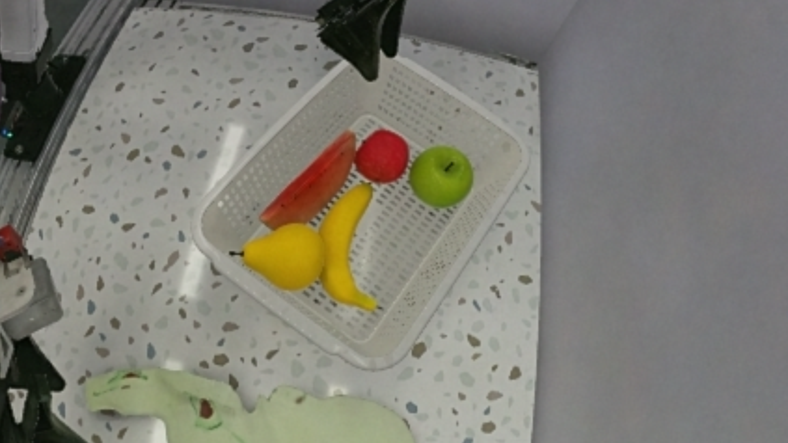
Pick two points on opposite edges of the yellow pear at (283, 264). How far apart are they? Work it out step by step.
Physical size ≈ 6.5 cm
Edges: (270, 234), (295, 289)
Apparent size = √((295 - 270)² + (289 - 234)²) = 60 px
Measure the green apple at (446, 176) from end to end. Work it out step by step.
Physical size ≈ 7.8 cm
Edges: (408, 176), (472, 176)
Apparent size = 472 - 408 = 64 px
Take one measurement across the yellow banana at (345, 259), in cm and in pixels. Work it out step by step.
Physical size ≈ 13.4 cm
Edges: (344, 193), (347, 304)
Apparent size = √((347 - 344)² + (304 - 193)²) = 111 px
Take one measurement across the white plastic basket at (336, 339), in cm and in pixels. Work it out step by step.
Physical size ≈ 26.4 cm
Edges: (262, 135), (463, 269)
Apparent size = √((463 - 262)² + (269 - 135)²) = 242 px
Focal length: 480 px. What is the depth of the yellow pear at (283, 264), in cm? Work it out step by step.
Distance from the camera = focal length × physical size / apparent size = 480 × 6.5 / 60 = 52.0 cm
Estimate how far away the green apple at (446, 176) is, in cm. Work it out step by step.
Distance from the camera = focal length × physical size / apparent size = 480 × 7.8 / 64 = 58.5 cm
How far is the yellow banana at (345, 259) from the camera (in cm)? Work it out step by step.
Distance from the camera = focal length × physical size / apparent size = 480 × 13.4 / 111 = 57.9 cm
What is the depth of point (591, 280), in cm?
52.0
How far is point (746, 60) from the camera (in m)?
0.30
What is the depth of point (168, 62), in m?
0.61
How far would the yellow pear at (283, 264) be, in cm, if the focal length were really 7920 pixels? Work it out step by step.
Distance from the camera = focal length × physical size / apparent size = 7920 × 6.5 / 60 = 858.0 cm
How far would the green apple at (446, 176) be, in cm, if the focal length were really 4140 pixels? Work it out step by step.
Distance from the camera = focal length × physical size / apparent size = 4140 × 7.8 / 64 = 504.6 cm
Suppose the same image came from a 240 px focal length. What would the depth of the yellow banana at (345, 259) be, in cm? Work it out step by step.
Distance from the camera = focal length × physical size / apparent size = 240 × 13.4 / 111 = 29.0 cm
